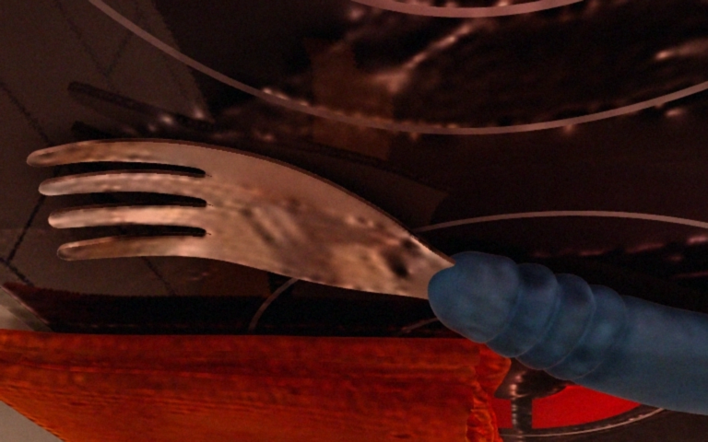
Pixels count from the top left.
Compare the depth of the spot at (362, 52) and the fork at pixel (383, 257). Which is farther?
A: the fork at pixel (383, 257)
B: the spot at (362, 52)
A
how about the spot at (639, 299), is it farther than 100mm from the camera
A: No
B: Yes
A
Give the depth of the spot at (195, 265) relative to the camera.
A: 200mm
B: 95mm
B
